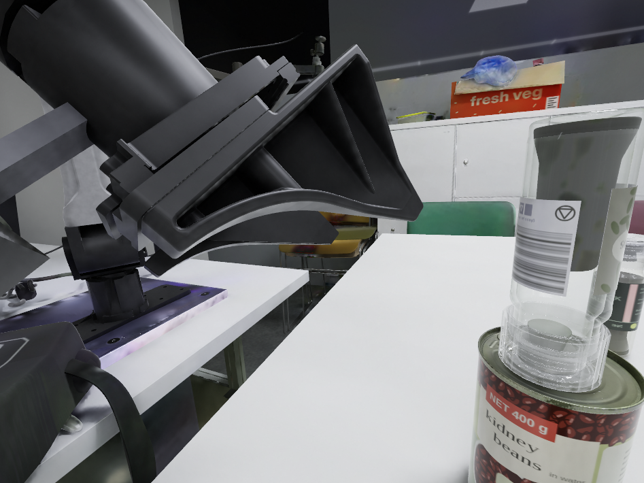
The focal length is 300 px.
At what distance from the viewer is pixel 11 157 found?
0.10 metres

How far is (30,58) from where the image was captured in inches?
3.93

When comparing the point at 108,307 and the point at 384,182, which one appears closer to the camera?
the point at 384,182

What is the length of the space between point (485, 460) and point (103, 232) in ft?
1.45

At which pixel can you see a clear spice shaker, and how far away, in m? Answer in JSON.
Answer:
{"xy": [552, 267], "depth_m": 0.143}

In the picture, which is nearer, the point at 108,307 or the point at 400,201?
the point at 400,201

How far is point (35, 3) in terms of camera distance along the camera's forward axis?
0.10m

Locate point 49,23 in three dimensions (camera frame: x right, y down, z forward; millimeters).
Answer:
(-88, -71, 96)

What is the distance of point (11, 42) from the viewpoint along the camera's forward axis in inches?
3.87

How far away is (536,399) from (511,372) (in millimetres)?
21

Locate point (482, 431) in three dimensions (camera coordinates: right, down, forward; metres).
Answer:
(0.097, 0.115, 0.180)

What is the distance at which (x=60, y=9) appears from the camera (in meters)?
0.10

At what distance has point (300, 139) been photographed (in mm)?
114

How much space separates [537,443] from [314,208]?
165 millimetres

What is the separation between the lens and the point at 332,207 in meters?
0.11

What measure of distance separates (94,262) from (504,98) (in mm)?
1843

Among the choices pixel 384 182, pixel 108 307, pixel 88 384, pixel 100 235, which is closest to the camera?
pixel 384 182

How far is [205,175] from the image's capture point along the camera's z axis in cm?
7.6
